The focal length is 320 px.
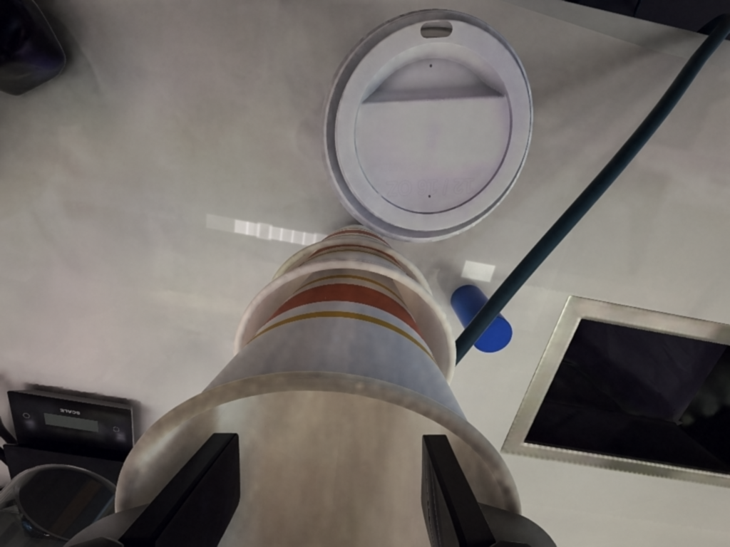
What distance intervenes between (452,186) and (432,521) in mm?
112

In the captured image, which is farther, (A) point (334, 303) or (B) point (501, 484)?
(A) point (334, 303)

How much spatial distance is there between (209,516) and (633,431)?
50.0 centimetres

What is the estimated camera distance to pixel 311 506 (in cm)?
11.4

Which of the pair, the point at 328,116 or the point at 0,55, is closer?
the point at 328,116

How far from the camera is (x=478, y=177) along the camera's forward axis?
0.13m

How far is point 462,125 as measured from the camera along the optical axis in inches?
4.91

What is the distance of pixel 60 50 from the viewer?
0.22m

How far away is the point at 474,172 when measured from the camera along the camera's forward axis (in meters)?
0.13

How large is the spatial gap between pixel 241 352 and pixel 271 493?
60 millimetres

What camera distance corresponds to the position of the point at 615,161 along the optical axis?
17.4 centimetres

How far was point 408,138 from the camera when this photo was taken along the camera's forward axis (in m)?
0.13

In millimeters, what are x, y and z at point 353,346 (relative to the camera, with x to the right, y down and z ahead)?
(-3, 17, 75)

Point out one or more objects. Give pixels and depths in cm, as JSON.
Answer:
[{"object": "black scale", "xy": [56, 426], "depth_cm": 31.8}, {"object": "dark teal cable", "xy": [482, 320], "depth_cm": 17.1}, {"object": "white lid", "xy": [439, 158], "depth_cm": 12.9}]

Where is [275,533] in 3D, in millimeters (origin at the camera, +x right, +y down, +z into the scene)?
(-29, 84, 104)

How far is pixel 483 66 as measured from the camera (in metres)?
0.12

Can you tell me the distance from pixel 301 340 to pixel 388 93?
0.10 metres

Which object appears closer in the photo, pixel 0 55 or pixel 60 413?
pixel 0 55
